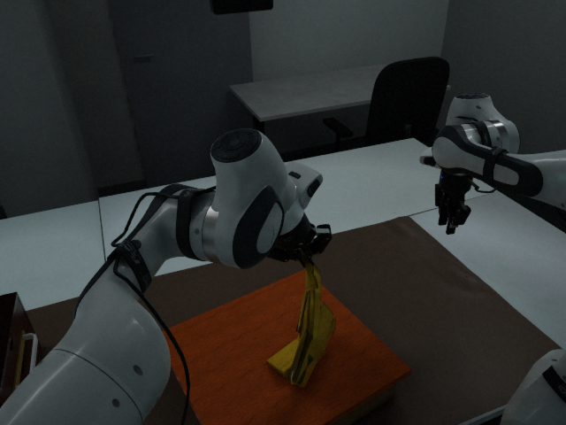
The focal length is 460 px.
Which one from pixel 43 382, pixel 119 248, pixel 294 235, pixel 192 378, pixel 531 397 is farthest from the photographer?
pixel 192 378

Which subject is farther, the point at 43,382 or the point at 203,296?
the point at 203,296

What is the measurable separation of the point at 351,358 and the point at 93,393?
81.1 cm

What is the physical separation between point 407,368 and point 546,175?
54.3 centimetres

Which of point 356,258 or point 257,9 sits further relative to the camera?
point 356,258

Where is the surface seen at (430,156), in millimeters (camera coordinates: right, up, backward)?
(349, 133, -1099)

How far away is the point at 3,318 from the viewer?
3.673ft

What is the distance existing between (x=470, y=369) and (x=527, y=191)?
0.60m

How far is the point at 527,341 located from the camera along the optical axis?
1276 millimetres

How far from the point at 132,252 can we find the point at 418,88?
88.63 inches

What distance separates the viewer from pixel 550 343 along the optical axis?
4.162 feet

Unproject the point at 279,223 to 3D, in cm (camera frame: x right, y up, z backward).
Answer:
(-0.4, -1.5, -62.5)

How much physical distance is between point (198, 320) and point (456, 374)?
2.239 feet

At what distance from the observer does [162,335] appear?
18.49 inches

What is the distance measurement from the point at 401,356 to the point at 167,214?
0.88 m

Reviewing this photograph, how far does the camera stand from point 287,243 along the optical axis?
0.75 meters

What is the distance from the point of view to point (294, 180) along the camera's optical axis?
72.2 centimetres

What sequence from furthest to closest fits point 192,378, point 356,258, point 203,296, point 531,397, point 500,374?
point 356,258 → point 203,296 → point 500,374 → point 192,378 → point 531,397

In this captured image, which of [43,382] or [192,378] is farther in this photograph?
[192,378]

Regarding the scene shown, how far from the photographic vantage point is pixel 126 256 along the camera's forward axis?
21.66 inches

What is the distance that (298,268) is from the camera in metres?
1.56

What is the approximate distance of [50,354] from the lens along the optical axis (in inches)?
16.56

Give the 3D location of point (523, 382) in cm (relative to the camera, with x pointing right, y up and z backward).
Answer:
(45.3, -32.0, -87.1)
